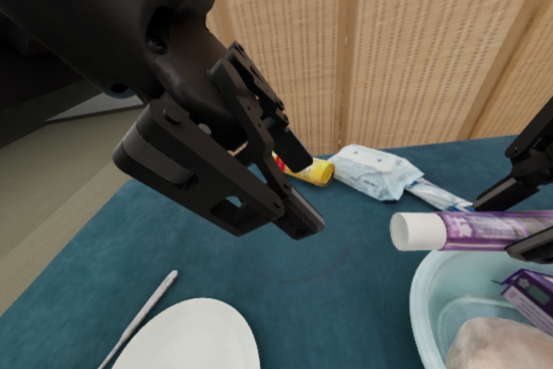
[request] Before I go further, how long is the wet wipes pack?
[reply] roughly 0.158 meters
[request] Find the true width of the wet wipes pack.
[reply] roughly 0.102 meters
[request] Depth estimate for the wet wipes pack, please.
[reply] roughly 0.415 meters
